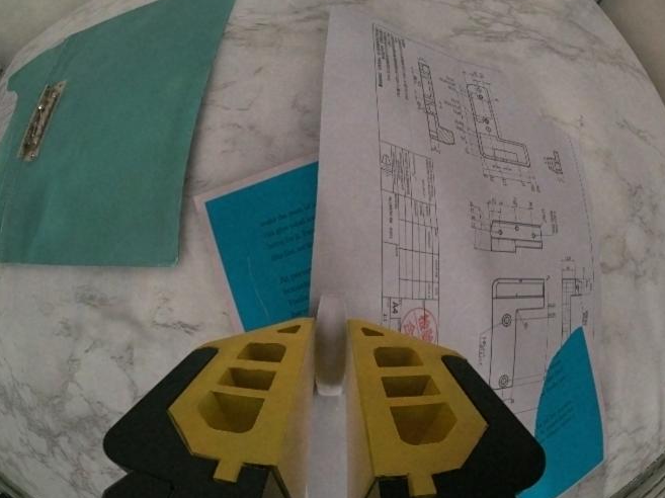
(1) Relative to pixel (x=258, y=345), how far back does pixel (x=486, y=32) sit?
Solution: about 12.2 cm
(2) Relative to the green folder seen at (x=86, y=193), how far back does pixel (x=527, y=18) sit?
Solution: about 3.5 cm
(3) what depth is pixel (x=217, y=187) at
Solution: about 16.6 cm
